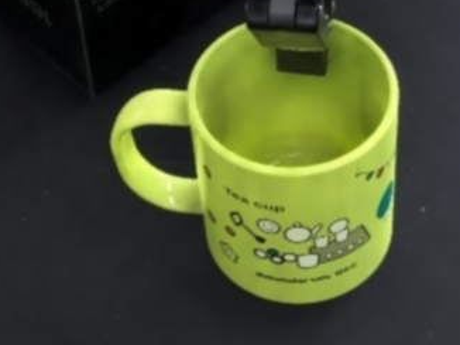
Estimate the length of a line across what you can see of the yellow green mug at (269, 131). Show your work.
Real span ≈ 11.7 cm
Endpoints: (196, 64), (390, 241)
Apparent span = sqrt((390 - 196)^2 + (241 - 64)^2) = 263 px
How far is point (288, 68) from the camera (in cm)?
71.6
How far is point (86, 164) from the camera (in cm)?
83.1
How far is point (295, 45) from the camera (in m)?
0.656
